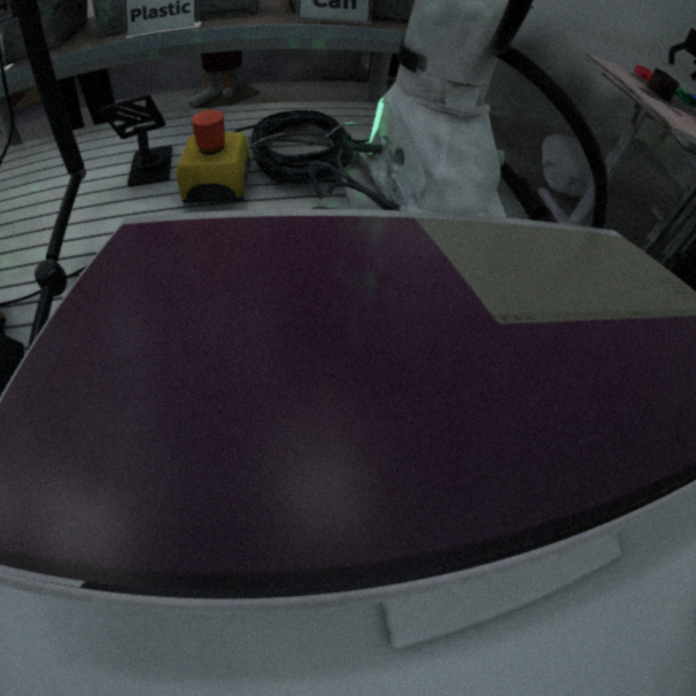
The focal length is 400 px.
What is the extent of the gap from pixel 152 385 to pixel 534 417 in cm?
18.6

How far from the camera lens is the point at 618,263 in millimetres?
357

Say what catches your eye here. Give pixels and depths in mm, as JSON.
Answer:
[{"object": "purple flat panel", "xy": [477, 355], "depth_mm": 218}, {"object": "phone stand", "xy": [151, 162], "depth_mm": 449}, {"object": "can sign", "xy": [327, 4], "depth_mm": 472}]

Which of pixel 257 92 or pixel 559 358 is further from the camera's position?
pixel 257 92

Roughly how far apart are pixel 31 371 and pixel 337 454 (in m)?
0.17

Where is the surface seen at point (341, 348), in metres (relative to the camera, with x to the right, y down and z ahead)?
(-0.003, 0.000, 0.214)

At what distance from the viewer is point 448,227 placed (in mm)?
371

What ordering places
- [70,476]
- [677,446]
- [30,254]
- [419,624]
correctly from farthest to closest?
[30,254]
[419,624]
[677,446]
[70,476]

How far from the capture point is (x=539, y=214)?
1.523 ft

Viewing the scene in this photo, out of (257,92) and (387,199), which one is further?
(257,92)

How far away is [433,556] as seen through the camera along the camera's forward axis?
0.417 feet

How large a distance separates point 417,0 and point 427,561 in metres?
0.48

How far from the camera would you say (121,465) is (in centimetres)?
14.2

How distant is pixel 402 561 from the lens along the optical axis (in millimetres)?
125

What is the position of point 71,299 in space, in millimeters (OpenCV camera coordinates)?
(-189, -31, 231)

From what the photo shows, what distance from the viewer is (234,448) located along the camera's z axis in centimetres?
15.8

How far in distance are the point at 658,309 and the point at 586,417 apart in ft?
0.65

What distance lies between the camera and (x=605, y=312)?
10.64 inches
